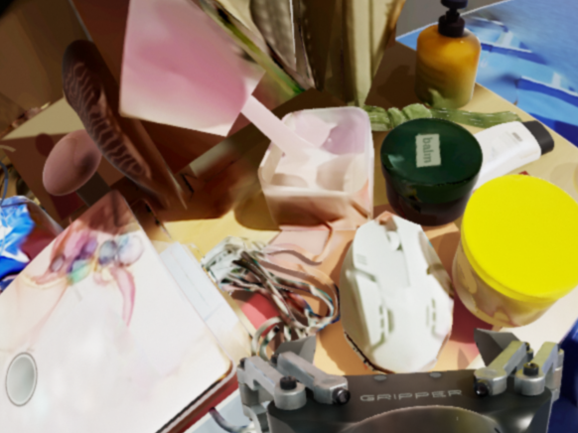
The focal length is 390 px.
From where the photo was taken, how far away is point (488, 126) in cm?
36.3

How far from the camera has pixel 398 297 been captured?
240 mm

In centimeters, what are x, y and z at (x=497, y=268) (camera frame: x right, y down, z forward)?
(12.2, 2.9, 20.7)

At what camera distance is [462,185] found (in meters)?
0.264

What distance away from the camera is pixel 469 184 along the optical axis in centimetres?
26.7

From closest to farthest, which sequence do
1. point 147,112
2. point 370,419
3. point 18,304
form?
point 370,419
point 147,112
point 18,304

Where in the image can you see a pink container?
(333, 170)

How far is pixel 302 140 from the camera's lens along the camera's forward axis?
330 mm

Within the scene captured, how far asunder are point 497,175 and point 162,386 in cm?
32.9

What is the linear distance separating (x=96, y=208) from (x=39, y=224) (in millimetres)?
71

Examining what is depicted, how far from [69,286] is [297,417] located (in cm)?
28.3

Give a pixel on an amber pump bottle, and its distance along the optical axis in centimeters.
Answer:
[441,65], 34.8 centimeters

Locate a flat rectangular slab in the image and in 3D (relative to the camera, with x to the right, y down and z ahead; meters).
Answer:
[112, 389], at (-0.133, 0.117, 0.246)

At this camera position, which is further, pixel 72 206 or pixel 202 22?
pixel 72 206

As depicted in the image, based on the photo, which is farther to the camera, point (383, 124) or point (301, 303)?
point (383, 124)

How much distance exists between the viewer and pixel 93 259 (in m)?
0.317

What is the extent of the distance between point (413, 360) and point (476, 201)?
0.369ft

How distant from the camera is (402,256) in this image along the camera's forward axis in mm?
262

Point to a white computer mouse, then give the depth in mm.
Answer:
[403, 267], 254 mm

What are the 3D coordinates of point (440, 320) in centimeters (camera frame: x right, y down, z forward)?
(9.7, 6.7, 23.4)

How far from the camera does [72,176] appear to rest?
1.166 ft
